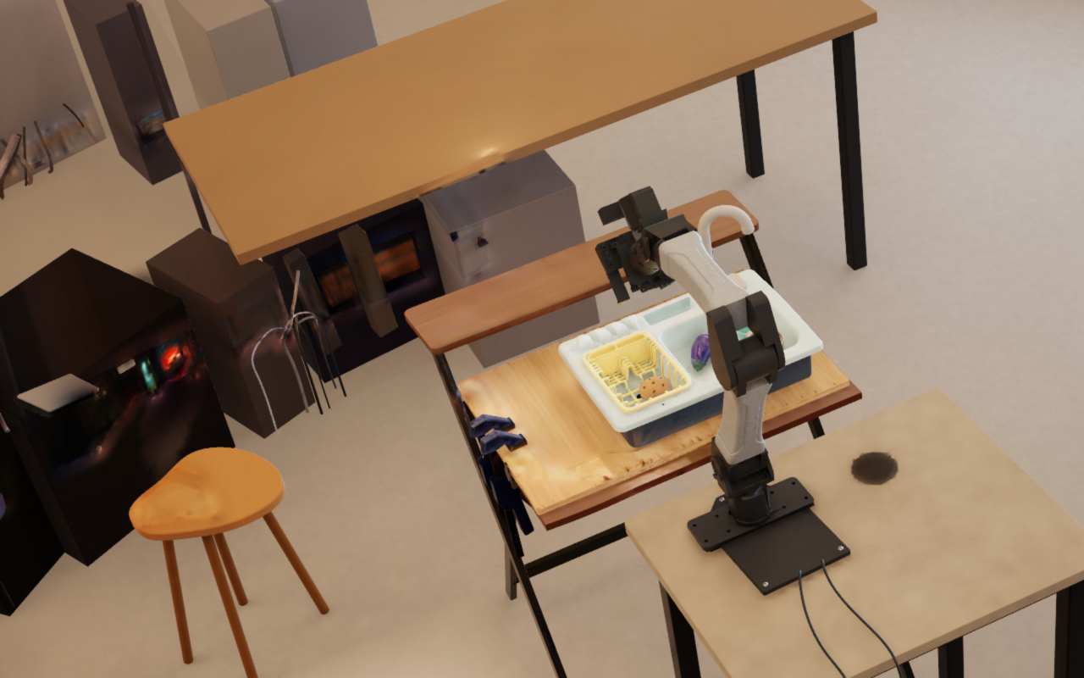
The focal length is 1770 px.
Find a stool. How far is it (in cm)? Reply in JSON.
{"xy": [210, 477], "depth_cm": 357.2}
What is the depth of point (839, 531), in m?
2.789
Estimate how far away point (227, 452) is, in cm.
362.3
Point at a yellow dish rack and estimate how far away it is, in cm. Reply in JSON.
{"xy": [607, 364], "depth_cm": 306.2}
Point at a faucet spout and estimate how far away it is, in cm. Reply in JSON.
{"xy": [742, 219], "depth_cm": 303.1}
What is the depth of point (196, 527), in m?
3.462
